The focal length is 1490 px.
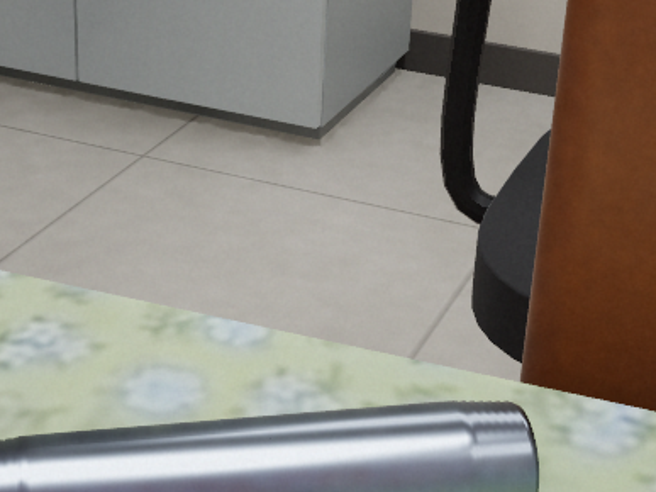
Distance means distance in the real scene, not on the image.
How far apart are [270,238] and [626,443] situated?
1.764 meters

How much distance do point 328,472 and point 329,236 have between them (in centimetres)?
183.4

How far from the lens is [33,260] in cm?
207.6

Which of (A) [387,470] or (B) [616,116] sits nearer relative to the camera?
(A) [387,470]

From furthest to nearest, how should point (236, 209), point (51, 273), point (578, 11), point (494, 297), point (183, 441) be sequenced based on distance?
point (236, 209) → point (51, 273) → point (494, 297) → point (578, 11) → point (183, 441)

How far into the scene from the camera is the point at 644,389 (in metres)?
0.473

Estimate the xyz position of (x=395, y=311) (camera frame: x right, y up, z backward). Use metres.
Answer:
(0.090, -0.087, -1.996)

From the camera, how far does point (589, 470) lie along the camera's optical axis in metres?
0.405

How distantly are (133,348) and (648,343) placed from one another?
0.523ft

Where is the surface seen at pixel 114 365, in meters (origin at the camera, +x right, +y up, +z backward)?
(-0.063, -0.035, -0.441)

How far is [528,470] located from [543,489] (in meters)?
0.034

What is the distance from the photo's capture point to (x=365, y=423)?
1.189 ft

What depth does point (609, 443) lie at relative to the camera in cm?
41.7

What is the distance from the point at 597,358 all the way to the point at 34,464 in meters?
0.203

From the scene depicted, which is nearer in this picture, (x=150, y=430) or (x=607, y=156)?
(x=150, y=430)

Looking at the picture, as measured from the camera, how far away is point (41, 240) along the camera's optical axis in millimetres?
2133

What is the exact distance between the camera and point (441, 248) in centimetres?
216.9

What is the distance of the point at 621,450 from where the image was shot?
0.414 m

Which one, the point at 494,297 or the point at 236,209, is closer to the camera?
the point at 494,297

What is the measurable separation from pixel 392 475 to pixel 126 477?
0.063 meters

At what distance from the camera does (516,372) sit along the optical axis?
1871 millimetres

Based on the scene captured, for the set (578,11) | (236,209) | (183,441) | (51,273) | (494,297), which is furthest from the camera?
(236,209)

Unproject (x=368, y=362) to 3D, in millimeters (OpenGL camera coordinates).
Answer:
(12, -35, -450)
